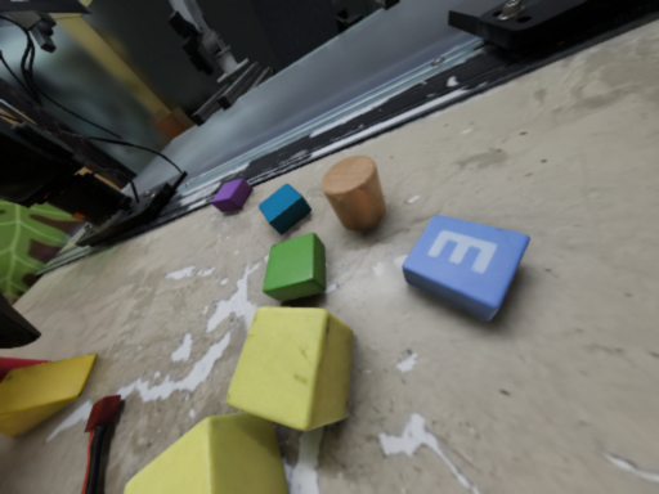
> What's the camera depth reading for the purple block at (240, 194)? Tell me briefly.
18.6 cm, roughly.
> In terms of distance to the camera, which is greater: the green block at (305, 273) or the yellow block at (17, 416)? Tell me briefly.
The yellow block is farther.
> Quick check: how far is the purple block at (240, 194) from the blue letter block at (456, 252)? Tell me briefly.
It comes to 18.4 cm.
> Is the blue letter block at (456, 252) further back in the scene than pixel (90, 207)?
nope
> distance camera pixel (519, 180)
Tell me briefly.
It's about 9.0 cm away.
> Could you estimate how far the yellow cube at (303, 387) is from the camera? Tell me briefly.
5.0 cm.
